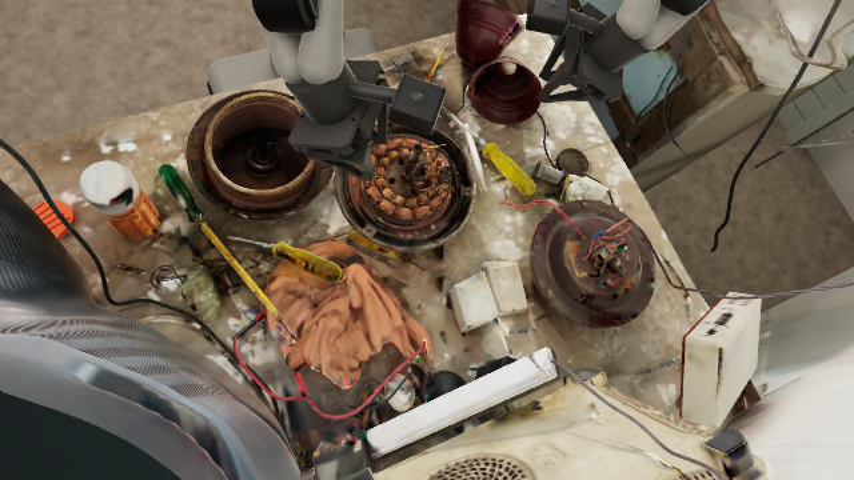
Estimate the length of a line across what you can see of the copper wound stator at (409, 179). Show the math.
Actual size ≈ 12.5 cm
Endpoints: (361, 189), (449, 171)
Size in the image = √((449 − 361)² + (189 − 171)²) = 90 px
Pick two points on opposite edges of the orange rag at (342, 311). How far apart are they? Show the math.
Actual size ≈ 16.5 cm
Endpoints: (277, 344), (389, 288)
Size in the image = √((389 − 277)² + (344 − 288)²) = 125 px
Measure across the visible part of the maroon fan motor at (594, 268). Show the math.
Actual size ≈ 19.0 cm
Endpoints: (565, 202), (619, 325)
Size in the image = √((619 − 565)² + (325 − 202)²) = 134 px
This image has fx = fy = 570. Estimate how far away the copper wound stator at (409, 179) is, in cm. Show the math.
Distance from the camera = focal length × actual size ÷ size in the image = 570 × 12.5 ÷ 90 = 79.2 cm
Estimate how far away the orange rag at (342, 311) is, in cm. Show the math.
Distance from the camera = focal length × actual size ÷ size in the image = 570 × 16.5 ÷ 125 = 75.2 cm
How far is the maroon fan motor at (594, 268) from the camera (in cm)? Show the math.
Distance from the camera = focal length × actual size ÷ size in the image = 570 × 19.0 ÷ 134 = 80.8 cm
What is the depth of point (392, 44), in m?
1.849
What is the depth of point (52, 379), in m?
0.286
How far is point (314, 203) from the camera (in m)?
0.812
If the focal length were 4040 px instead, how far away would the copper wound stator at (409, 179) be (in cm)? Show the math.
Distance from the camera = focal length × actual size ÷ size in the image = 4040 × 12.5 ÷ 90 = 561.1 cm
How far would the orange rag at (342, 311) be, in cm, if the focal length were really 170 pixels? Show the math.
Distance from the camera = focal length × actual size ÷ size in the image = 170 × 16.5 ÷ 125 = 22.4 cm
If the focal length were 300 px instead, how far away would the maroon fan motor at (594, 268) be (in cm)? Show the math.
Distance from the camera = focal length × actual size ÷ size in the image = 300 × 19.0 ÷ 134 = 42.5 cm
